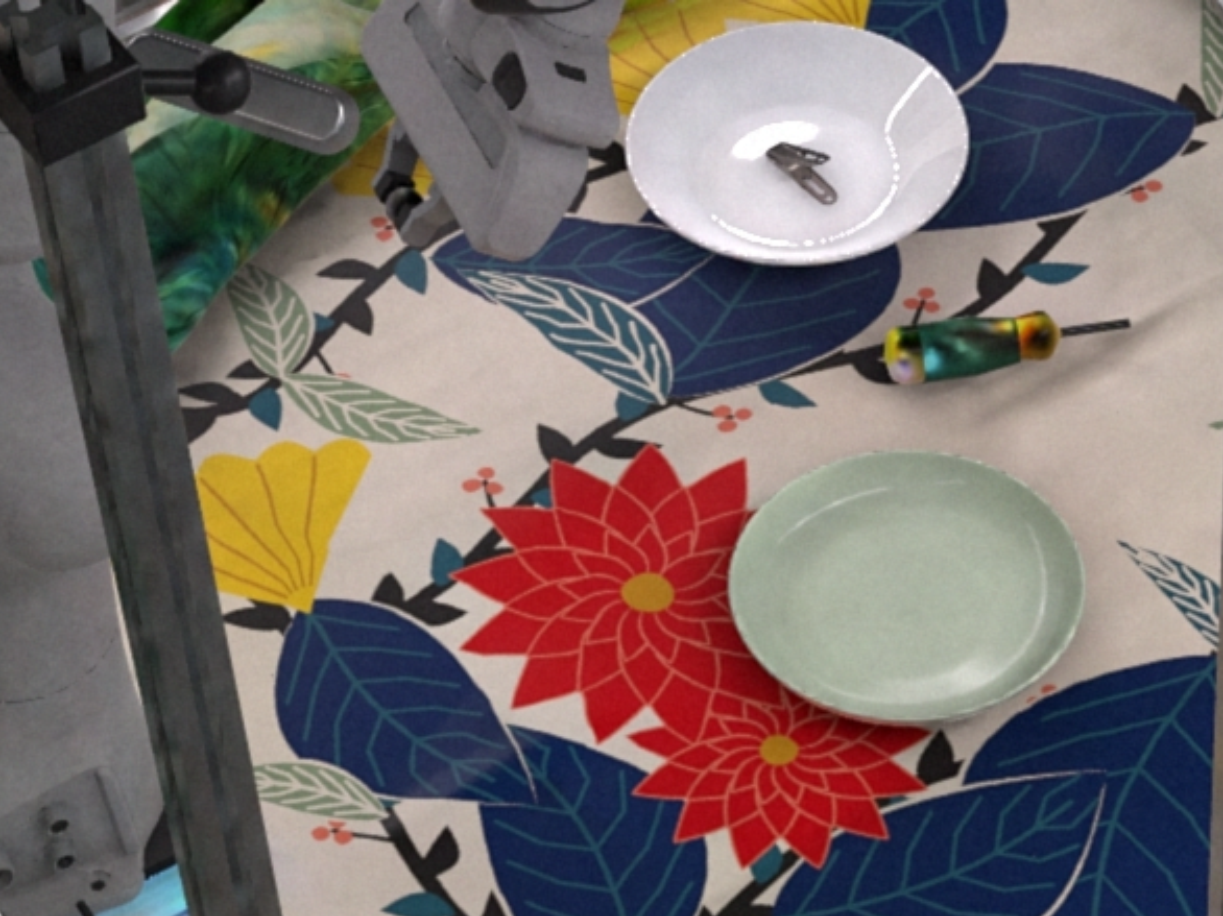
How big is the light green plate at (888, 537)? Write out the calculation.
Physical span ~ 19.7 cm
Edges: (728, 587), (1084, 587)
Span in the image = 1084 - 728 = 356 px
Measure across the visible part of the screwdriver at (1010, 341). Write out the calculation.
Physical span ~ 14.5 cm
Edges: (884, 358), (1131, 325)
Span in the image = sqrt((1131 - 884)**2 + (358 - 325)**2) = 249 px
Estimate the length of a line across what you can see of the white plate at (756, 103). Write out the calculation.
Physical span ~ 20.2 cm
Edges: (626, 142), (967, 142)
Span in the image = 967 - 626 = 341 px
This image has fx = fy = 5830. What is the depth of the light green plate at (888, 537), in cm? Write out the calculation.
Depth = focal length * physical span / span in the image = 5830 * 19.7 / 356 = 322.6 cm
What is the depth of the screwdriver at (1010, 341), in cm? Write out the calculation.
Depth = focal length * physical span / span in the image = 5830 * 14.5 / 249 = 339.5 cm
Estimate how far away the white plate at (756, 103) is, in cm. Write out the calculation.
Depth = focal length * physical span / span in the image = 5830 * 20.2 / 341 = 345.4 cm
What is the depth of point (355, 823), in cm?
317.0
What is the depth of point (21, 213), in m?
2.810
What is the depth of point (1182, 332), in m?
3.378
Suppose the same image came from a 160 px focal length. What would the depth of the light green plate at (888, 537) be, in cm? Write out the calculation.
Depth = focal length * physical span / span in the image = 160 * 19.7 / 356 = 8.9 cm
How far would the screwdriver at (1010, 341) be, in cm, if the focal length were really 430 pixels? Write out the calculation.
Depth = focal length * physical span / span in the image = 430 * 14.5 / 249 = 25.0 cm
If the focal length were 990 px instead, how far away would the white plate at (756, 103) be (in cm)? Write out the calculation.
Depth = focal length * physical span / span in the image = 990 * 20.2 / 341 = 58.6 cm
